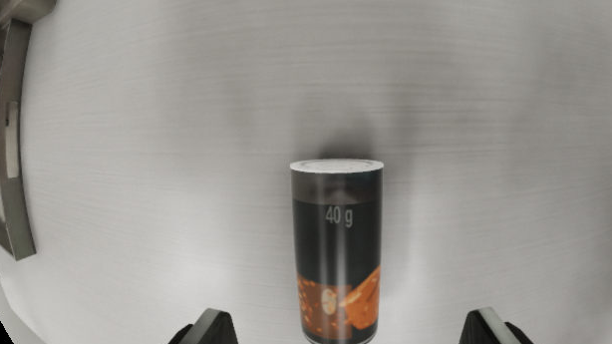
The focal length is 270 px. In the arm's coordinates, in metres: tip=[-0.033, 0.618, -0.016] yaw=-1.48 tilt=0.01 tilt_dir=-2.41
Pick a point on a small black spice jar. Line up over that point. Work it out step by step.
Small black spice jar: pixel (346, 238)
Spot straight below the gripper: (348, 286)
Error right in the picture ≈ -0.001 m
Error up in the picture ≈ 0.022 m
Picture right, in the arm's axes = (cos(yaw), sin(yaw)) = (cos(-1.48), sin(-1.48)) = (0.091, -0.996)
Picture up, in the arm's axes = (-sin(yaw), cos(yaw)) = (0.996, 0.091)
Move = error right * picture right + error up * picture up = -0.001 * (0.091, -0.996) + 0.022 * (0.996, 0.091) = (0.022, 0.003) m
New position = tip + move = (-0.033, 0.618) + (0.022, 0.003) = (-0.011, 0.621) m
Distance to move = sqrt(0.022^2 + 0.003^2) = 0.022 m
Lined up before the move (within 0.02 m)? 0.022 >= 0.02, so no
